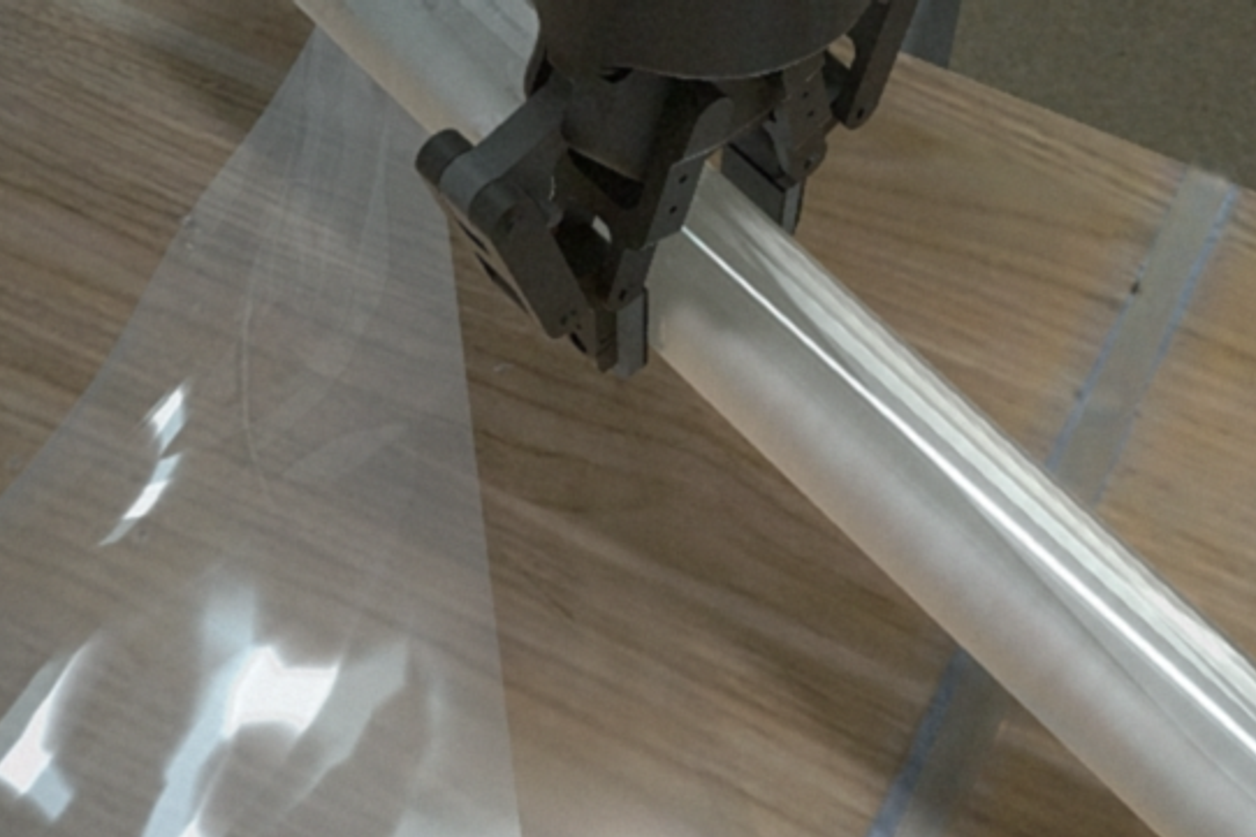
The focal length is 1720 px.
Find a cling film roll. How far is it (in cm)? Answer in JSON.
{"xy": [974, 559], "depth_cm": 39.3}
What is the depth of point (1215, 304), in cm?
55.3
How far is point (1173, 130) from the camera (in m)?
1.758
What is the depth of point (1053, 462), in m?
0.519
